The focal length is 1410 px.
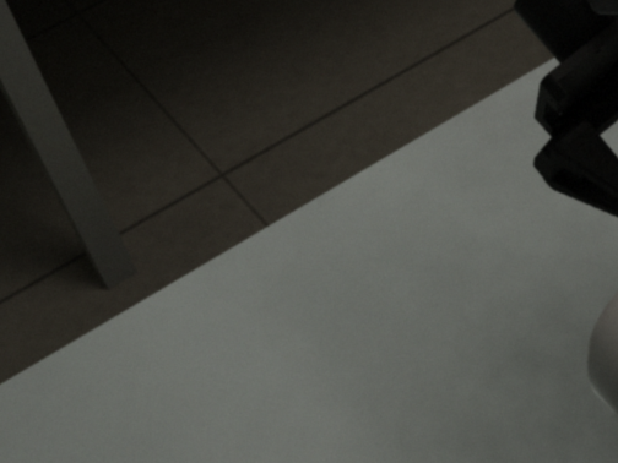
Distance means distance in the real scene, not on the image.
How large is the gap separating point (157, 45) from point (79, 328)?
651mm

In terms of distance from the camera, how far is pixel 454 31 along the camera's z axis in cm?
234.6

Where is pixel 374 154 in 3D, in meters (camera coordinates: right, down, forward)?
(0.102, -0.119, 2.179)

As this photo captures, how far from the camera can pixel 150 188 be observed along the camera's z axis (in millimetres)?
2252

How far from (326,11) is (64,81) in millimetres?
477

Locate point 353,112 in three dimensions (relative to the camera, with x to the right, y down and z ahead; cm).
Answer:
(7.2, -19.2, 226.3)

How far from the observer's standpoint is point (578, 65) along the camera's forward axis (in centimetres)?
65.5

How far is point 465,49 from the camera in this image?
2306 mm

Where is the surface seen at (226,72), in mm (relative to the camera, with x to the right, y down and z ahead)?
(-141, -271, 2415)

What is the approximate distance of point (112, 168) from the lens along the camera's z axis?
230.8 centimetres

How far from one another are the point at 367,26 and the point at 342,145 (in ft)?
0.979

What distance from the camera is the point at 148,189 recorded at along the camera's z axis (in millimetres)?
2251

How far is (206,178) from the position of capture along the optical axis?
7.335ft

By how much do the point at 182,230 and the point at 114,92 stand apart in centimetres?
39.9

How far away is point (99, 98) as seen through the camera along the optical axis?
244.8 centimetres

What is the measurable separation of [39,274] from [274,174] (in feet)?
1.267

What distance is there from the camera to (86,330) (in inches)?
81.34
